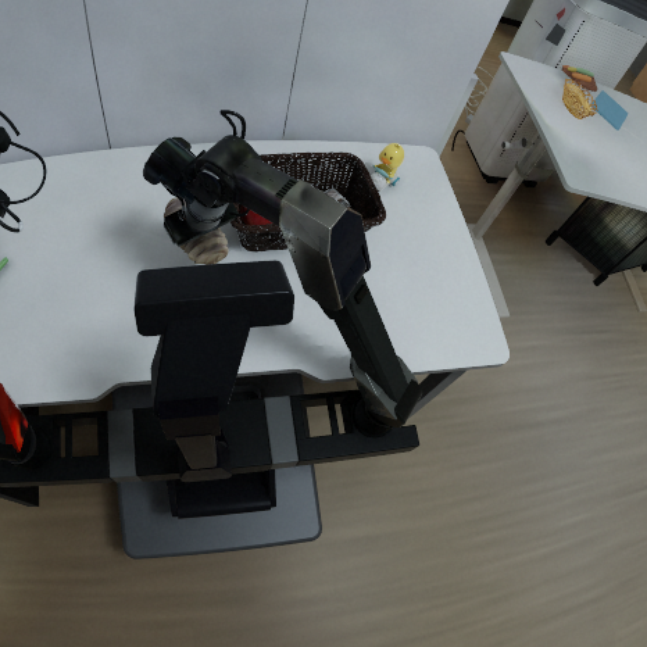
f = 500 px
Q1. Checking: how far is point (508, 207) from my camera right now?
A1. about 225 cm

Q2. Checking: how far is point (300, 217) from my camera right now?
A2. about 54 cm

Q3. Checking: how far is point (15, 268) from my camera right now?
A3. about 85 cm

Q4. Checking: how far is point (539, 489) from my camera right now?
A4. about 163 cm

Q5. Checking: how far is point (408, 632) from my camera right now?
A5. about 133 cm

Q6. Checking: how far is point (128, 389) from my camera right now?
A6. about 123 cm

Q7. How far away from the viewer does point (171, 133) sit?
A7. about 103 cm

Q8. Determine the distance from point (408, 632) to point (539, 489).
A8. about 70 cm

